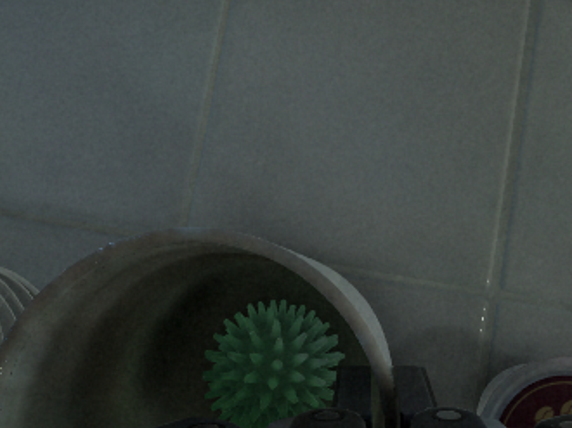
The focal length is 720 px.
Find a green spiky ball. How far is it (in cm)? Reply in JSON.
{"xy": [290, 357], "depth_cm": 20.2}
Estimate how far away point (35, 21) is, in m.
0.26
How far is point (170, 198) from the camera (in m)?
0.26
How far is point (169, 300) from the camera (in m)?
0.22
